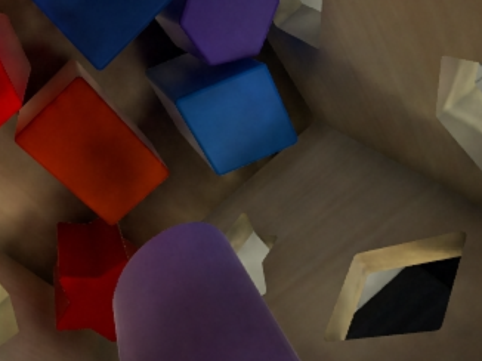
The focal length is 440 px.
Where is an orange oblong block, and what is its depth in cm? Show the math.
Pixel: (51, 123)
Endpoints: (36, 93), (143, 199)
Size in the image = sqrt((143 - 36)^2 + (199 - 93)^2) = 151 px
True size ≈ 4.4 cm
Depth = focal length * true size / size in the image = 440 * 4.4 / 151 = 12.8 cm
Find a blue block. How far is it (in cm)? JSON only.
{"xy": [244, 105], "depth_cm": 11.6}
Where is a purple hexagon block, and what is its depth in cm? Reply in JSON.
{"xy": [219, 17], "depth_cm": 10.9}
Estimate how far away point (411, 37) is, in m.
0.08
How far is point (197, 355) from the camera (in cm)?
6.5
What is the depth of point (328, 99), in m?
0.14
